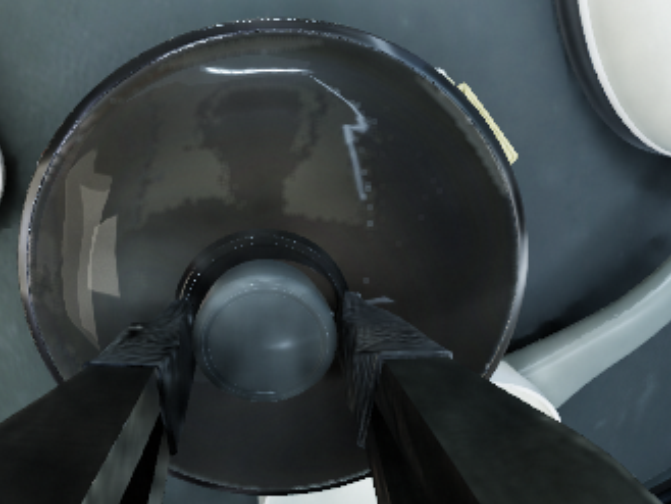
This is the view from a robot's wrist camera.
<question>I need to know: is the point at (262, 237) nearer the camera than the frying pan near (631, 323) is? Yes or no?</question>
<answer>Yes</answer>
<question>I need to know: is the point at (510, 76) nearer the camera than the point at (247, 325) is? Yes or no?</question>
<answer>No</answer>
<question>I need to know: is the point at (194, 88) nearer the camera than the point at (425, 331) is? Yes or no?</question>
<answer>Yes</answer>
